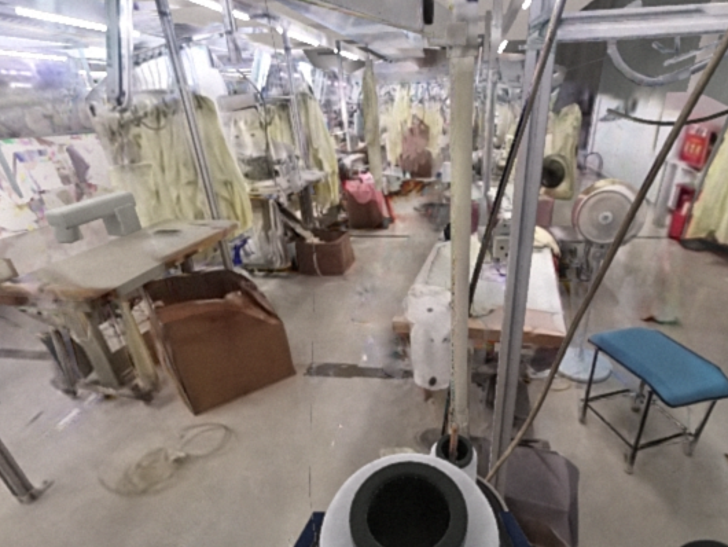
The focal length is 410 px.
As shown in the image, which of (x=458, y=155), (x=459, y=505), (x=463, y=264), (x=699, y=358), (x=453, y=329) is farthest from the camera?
(x=699, y=358)

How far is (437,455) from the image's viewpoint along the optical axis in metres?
0.280

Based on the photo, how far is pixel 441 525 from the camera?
0.353 feet

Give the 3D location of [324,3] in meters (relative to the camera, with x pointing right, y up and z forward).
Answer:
(-0.008, 0.064, 0.109)

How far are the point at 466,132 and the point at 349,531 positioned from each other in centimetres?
26.1

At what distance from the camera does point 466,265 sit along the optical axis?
328 millimetres

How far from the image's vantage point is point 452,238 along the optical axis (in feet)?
1.056

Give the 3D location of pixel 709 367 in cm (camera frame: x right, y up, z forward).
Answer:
(138.2, -37.6, 143.6)

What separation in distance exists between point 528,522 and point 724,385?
0.962 m

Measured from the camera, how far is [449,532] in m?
0.084

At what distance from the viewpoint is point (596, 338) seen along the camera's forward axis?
1685 millimetres

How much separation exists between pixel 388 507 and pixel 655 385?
1713 mm

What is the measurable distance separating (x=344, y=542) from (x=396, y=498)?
0.022 metres

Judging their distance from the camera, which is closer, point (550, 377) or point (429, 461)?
point (429, 461)

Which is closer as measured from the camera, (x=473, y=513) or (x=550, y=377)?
(x=473, y=513)

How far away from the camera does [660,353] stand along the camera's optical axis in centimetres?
153.7

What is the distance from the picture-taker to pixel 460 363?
368 millimetres
